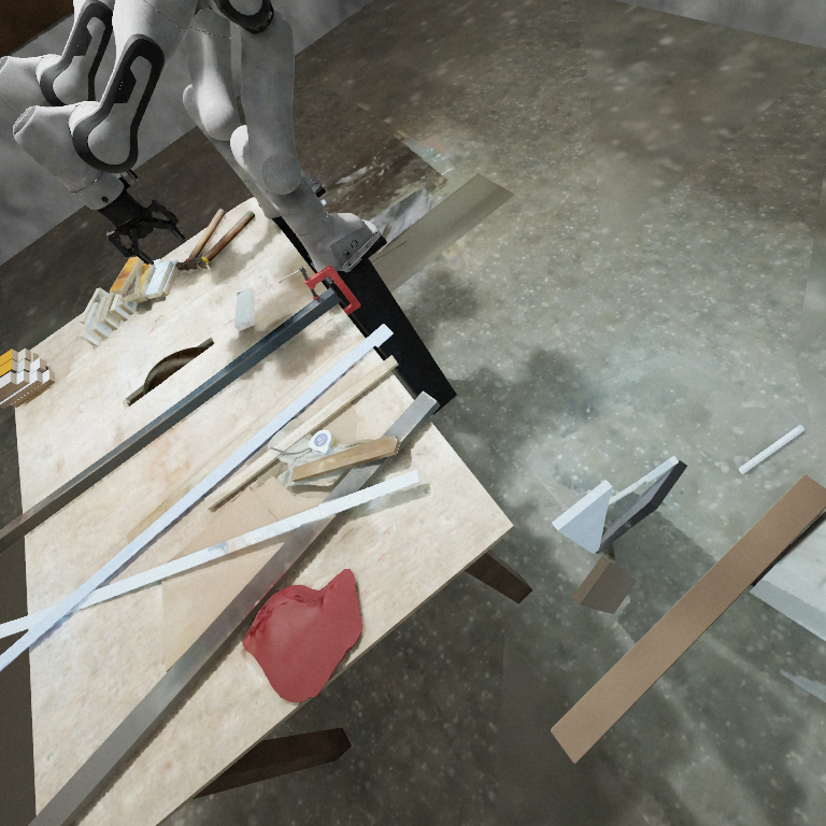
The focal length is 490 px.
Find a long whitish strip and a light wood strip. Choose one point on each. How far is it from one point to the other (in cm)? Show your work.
Long whitish strip: pixel (105, 594), depth ≈ 114.0 cm
Light wood strip: pixel (356, 390), depth ≈ 121.2 cm
Offset across the image ≈ 73.9 cm
Depth offset = 121.2 - 114.0 = 7.2 cm
Total distance = √(offset across the image² + depth offset²) = √(73.9² + 7.2²) = 74.2 cm
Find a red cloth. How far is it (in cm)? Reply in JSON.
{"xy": [302, 664], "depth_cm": 92.5}
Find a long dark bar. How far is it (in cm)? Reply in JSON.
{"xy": [222, 379], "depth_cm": 134.8}
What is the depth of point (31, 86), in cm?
116.6
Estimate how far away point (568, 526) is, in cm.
91.8
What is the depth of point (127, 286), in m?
1.600
